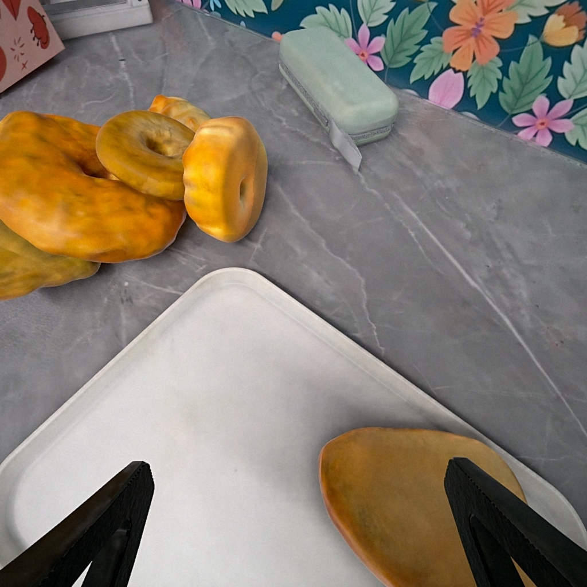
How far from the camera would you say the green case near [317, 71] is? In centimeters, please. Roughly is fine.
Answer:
33 cm.
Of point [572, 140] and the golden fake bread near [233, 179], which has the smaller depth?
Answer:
The golden fake bread near [233, 179].
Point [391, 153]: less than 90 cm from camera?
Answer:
Yes.
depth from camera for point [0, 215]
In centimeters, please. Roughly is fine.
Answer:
20 cm.
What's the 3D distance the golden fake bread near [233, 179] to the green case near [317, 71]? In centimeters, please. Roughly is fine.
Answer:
20 cm.
